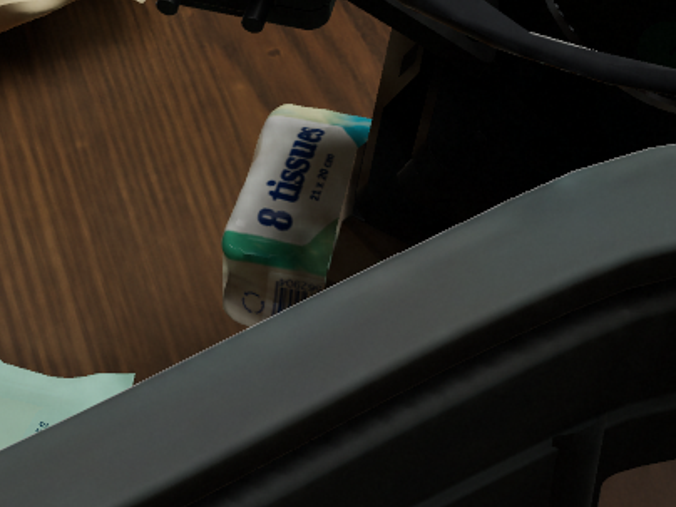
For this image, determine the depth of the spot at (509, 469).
~29.5 centimeters
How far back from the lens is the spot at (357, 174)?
~48.2 centimeters
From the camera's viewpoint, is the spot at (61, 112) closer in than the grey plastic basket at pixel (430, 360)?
no
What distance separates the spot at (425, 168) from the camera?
~45.9 centimeters
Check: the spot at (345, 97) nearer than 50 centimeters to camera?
no
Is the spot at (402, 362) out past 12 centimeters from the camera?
yes
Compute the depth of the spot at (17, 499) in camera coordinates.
~25.5 centimeters
